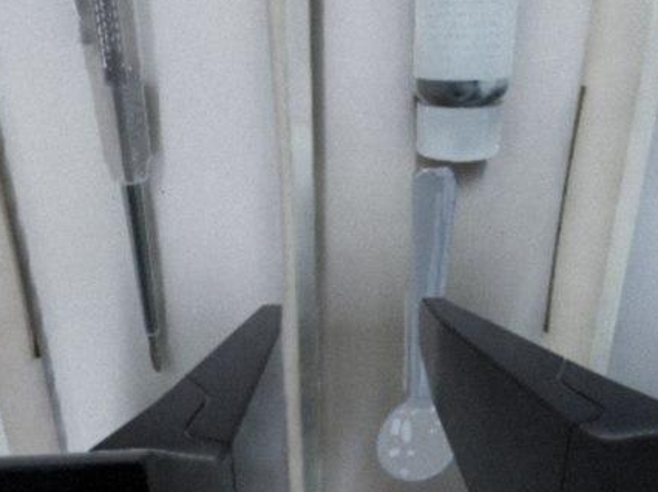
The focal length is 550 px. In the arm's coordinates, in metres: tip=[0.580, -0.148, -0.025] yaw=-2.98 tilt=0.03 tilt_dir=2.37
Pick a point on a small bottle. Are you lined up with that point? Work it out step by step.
Small bottle: pixel (471, 3)
Going straight down, the gripper lands at: (325, 221)
Offset right in the image ≈ 0.031 m
Offset up in the image ≈ 0.060 m
Image right, in the arm's axes = (cos(yaw), sin(yaw)) = (cos(-2.98), sin(-2.98)) = (-0.987, -0.161)
Image up, in the arm's axes = (-sin(yaw), cos(yaw)) = (0.161, -0.987)
Move = offset right × image right + offset up × image up = 0.031 × (-0.987, -0.161) + 0.060 × (0.161, -0.987) = (-0.021, -0.064) m
Target = tip + move = (0.580, -0.148) + (-0.021, -0.064) = (0.559, -0.212) m
Distance to move = √((-0.021)² + (-0.064)²) = 0.067 m
Lined up (within 0.02 m)? 0.067 ≥ 0.02, so no
